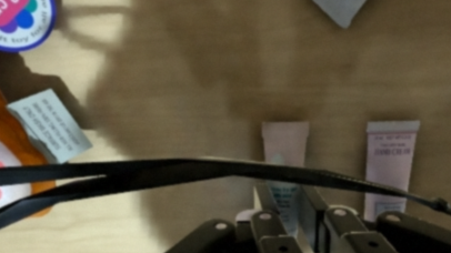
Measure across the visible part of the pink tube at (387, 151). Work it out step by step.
True size ~ 2.6 cm
Opposite edges: (367, 148), (413, 156)
Apparent size = sqrt((413 - 367)**2 + (156 - 148)**2) = 47 px
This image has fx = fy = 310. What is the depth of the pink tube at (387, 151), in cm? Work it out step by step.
Depth = focal length * true size / apparent size = 310 * 2.6 / 47 = 17.1 cm
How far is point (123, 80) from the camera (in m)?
0.159
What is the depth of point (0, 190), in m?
0.125
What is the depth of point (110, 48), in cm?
15.4
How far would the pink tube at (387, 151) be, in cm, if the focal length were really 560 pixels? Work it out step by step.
Depth = focal length * true size / apparent size = 560 * 2.6 / 47 = 31.0 cm
